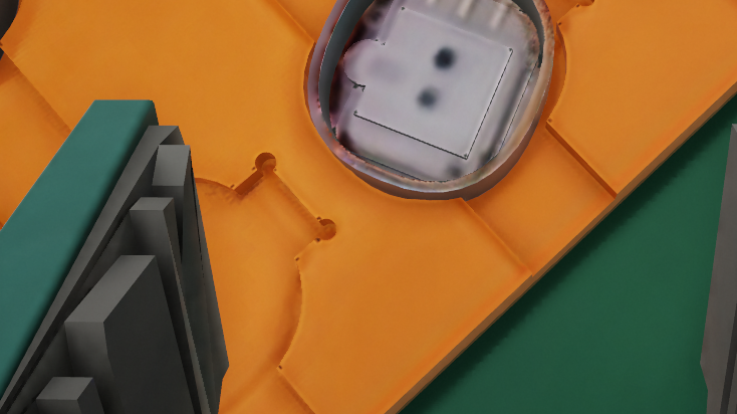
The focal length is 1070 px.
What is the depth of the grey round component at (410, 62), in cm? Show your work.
Real size: about 2.6 cm
Edge pixels: (324, 25), (540, 118)
Size in the image = sqrt((540 - 324)^2 + (118 - 25)^2) = 235 px
Depth = focal length * real size / size in the image = 1070 * 2.6 / 235 = 11.8 cm
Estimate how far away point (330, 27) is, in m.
0.119
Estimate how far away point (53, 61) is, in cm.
12.3
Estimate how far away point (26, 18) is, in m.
0.125
